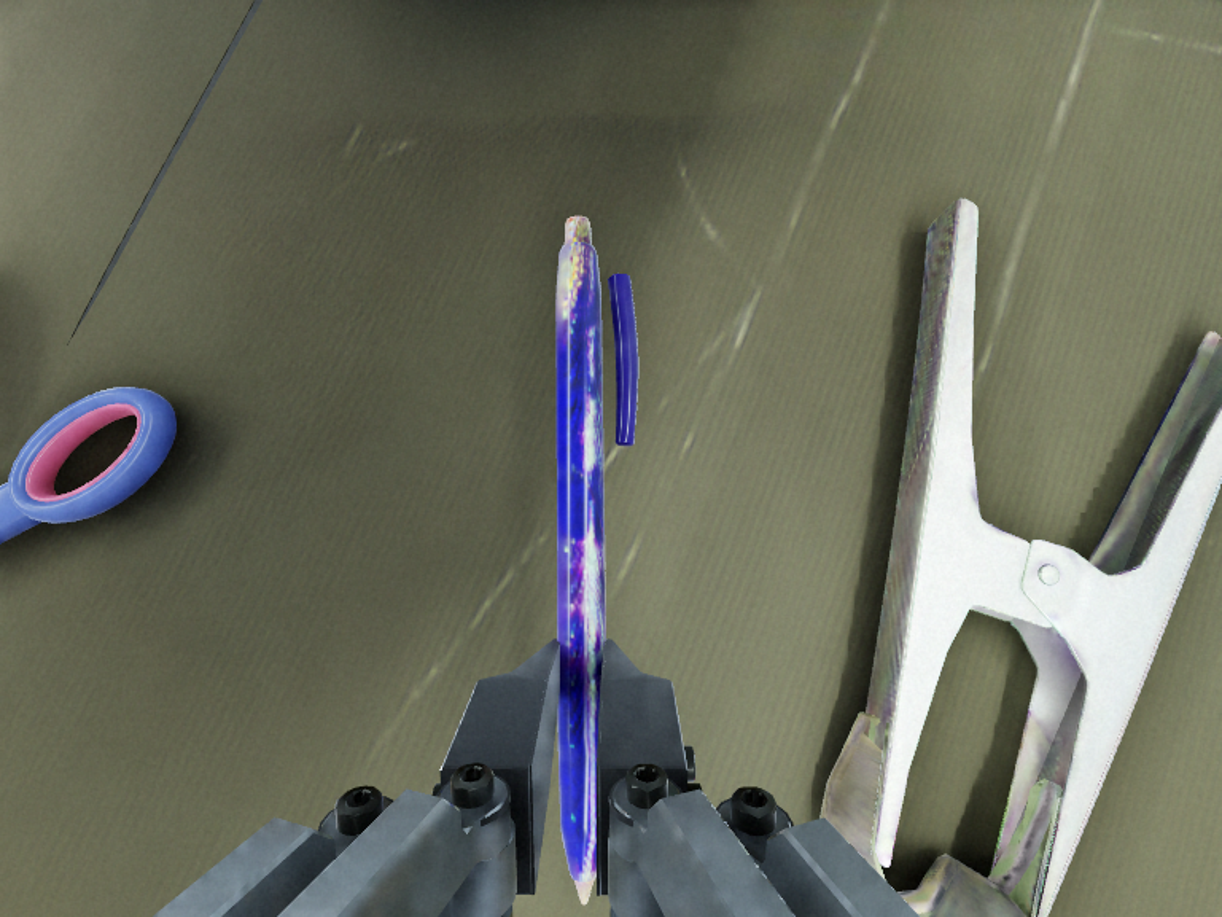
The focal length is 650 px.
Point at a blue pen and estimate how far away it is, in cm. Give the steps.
Pixel: (583, 516)
Endpoints: (579, 216), (583, 904)
Size in pixels = √((583 − 579)² + (904 − 216)²) = 688 px
Physical size ≈ 15.3 cm
Depth = focal length × physical size ÷ size in pixels = 650 × 15.3 ÷ 688 = 14.5 cm
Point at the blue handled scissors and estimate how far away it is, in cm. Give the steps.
Pixel: (143, 452)
Endpoints: (55, 414), (104, 512)
Size in pixels = √((104 − 55)² + (512 − 414)²) = 110 px
Physical size ≈ 3.3 cm
Depth = focal length × physical size ÷ size in pixels = 650 × 3.3 ÷ 110 = 19.5 cm
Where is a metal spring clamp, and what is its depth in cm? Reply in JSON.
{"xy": [1117, 599], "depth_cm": 18.3}
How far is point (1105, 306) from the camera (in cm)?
22.0
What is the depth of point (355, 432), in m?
0.209
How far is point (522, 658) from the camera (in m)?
0.200
